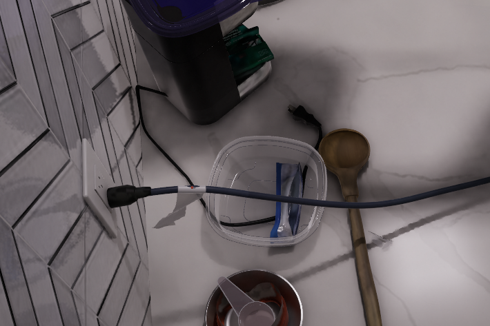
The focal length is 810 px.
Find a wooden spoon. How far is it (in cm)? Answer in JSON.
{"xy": [343, 155], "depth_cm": 120.3}
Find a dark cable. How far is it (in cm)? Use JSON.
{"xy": [323, 202], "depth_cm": 104.2}
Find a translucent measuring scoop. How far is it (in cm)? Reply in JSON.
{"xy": [249, 324], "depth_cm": 109.4}
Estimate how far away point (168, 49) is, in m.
1.11
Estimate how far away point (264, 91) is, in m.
1.29
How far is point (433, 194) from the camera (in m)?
1.10
